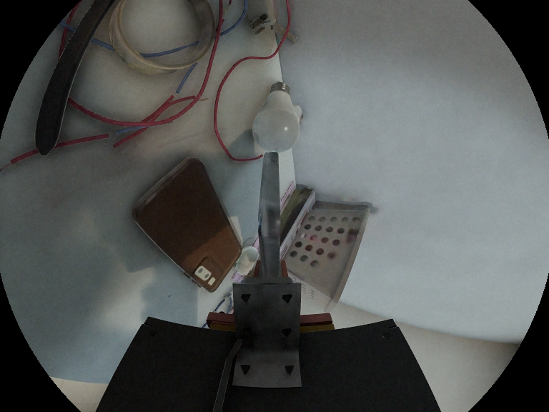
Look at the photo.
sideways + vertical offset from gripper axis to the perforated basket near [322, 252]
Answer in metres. The sideways and vertical offset from the gripper's axis to the perforated basket near [322, 252] is 0.086 m to the right and 0.071 m down.
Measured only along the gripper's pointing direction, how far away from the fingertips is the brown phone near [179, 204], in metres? The brown phone near [179, 204] is 0.008 m ahead.
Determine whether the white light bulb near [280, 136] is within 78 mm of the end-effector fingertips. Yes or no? No
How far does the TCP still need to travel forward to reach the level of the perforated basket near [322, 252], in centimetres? About 14.0 cm, forward only.
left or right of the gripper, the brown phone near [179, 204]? Left for the brown phone near [179, 204].
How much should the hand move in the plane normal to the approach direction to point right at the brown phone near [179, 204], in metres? Shift 0.080 m to the left and 0.059 m up.
